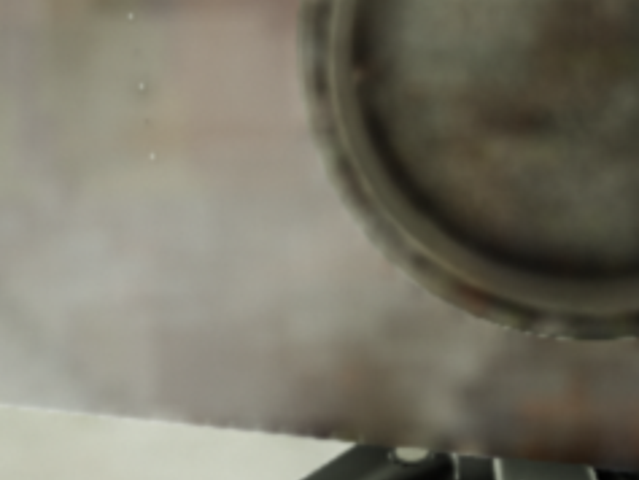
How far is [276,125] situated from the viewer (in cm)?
10.3

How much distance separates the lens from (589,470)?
0.109 m

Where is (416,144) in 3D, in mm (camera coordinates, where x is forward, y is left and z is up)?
(108, -12, 11)

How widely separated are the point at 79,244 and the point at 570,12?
65mm

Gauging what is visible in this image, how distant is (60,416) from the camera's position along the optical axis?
19.2 centimetres

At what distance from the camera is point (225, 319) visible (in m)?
0.115

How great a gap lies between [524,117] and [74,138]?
5.3 centimetres

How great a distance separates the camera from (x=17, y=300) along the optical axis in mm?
123

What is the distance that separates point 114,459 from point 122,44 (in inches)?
4.54

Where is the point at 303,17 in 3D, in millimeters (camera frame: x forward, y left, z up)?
(97, 2, 23)

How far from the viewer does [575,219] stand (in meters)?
0.106

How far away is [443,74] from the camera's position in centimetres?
10.4

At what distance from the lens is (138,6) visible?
10.2 centimetres

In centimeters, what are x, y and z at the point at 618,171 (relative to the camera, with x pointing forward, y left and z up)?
(10.2, -3.4, 0.8)

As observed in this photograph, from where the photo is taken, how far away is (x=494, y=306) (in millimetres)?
103
